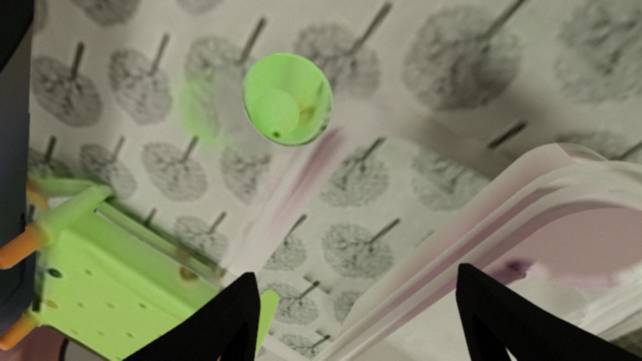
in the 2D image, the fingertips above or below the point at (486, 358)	Above
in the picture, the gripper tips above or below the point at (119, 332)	Above
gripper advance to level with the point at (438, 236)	8.3 cm
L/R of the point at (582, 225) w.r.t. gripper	Right
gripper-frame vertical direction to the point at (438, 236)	Down
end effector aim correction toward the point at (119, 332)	Left 17.7 cm, down 16.1 cm
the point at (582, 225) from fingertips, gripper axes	Right 12.5 cm, down 2.9 cm, forward 8.1 cm
